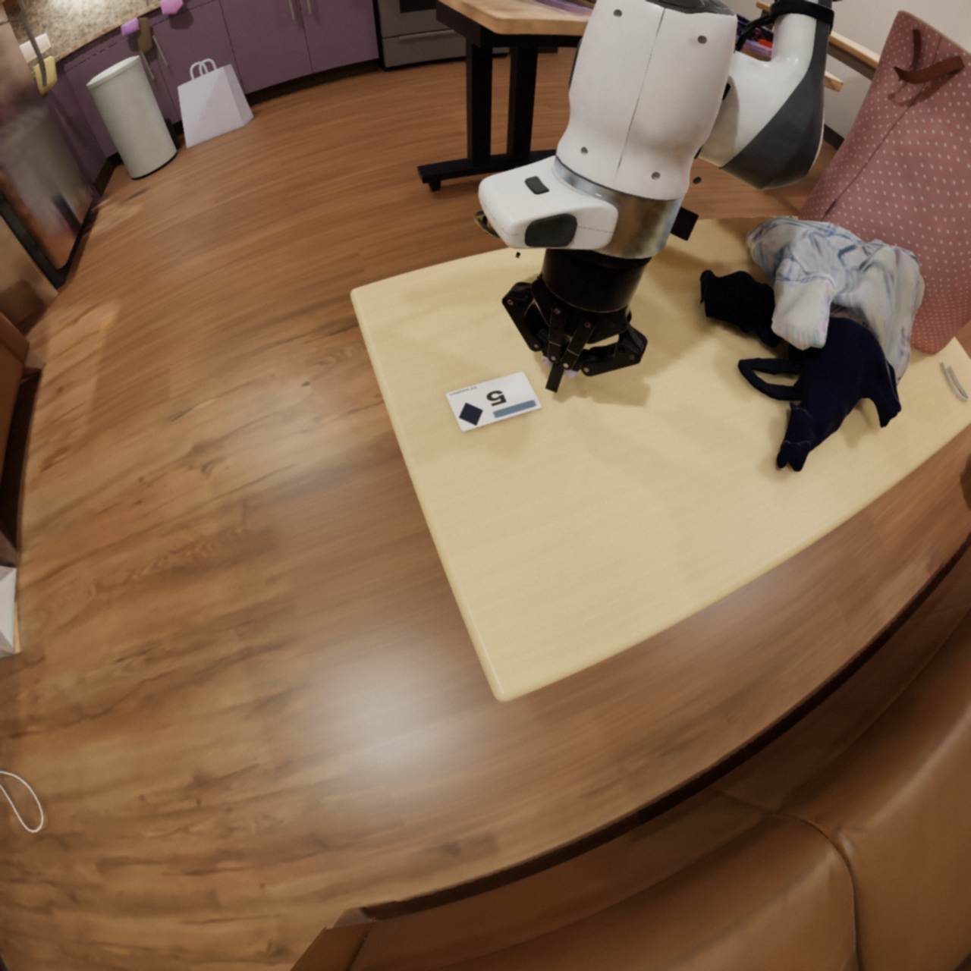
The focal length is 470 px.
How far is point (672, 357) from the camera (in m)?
0.50
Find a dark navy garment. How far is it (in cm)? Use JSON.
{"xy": [835, 375], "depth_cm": 43.0}
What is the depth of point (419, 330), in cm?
51.1
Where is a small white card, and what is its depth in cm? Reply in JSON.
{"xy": [516, 401], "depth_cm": 47.0}
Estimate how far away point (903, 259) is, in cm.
38.5
